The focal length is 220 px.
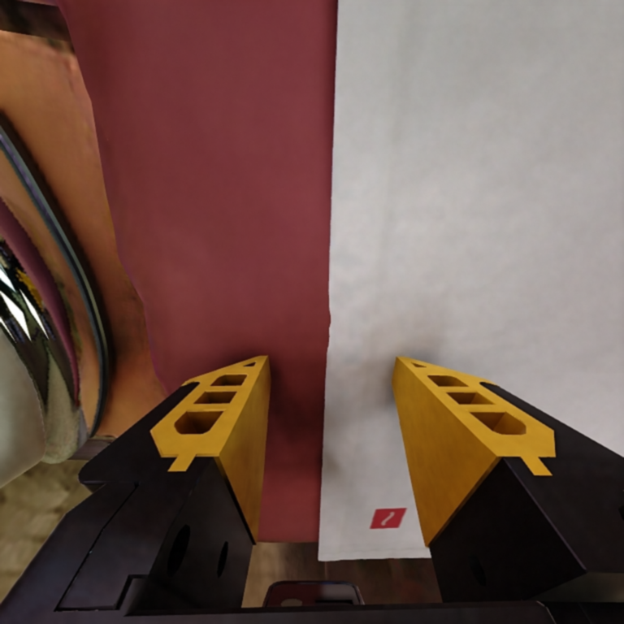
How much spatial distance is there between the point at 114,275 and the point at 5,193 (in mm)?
45

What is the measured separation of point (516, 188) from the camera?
80mm

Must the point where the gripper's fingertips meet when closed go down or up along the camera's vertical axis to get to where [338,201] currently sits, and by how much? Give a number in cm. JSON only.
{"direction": "up", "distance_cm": 6.7}

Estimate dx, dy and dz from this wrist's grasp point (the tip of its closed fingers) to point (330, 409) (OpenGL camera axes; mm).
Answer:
(0, -24, -8)

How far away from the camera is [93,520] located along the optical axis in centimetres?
3.5

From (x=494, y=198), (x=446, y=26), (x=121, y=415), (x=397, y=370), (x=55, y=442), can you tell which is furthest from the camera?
(x=121, y=415)

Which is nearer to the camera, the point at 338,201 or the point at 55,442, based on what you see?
the point at 338,201

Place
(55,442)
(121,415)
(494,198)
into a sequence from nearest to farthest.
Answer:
1. (494,198)
2. (55,442)
3. (121,415)

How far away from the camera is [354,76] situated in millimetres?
66

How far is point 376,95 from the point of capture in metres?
0.068

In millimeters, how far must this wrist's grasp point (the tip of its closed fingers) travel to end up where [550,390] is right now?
126

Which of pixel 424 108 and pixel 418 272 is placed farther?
pixel 418 272

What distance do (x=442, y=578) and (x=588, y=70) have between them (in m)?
0.159

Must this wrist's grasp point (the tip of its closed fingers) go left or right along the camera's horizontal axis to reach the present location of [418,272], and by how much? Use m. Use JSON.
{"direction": "right", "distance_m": 0.033}

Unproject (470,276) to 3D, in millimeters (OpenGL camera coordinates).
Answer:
(66, 15, -93)

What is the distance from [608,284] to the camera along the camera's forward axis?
9.6 centimetres

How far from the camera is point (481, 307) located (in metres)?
0.099

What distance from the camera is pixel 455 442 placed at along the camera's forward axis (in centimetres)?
6.0

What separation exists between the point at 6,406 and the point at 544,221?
0.243 meters

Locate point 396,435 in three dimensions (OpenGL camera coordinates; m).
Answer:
(0.050, -0.072, -0.131)

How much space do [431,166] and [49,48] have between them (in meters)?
0.146

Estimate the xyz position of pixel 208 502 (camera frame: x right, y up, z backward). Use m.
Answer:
(-0.021, -0.039, -0.045)

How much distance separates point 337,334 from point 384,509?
167 mm

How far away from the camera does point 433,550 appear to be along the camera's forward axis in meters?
0.073

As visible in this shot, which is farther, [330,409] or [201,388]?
[330,409]

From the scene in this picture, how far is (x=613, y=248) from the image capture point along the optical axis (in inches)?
3.52

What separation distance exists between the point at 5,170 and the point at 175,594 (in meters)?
0.152
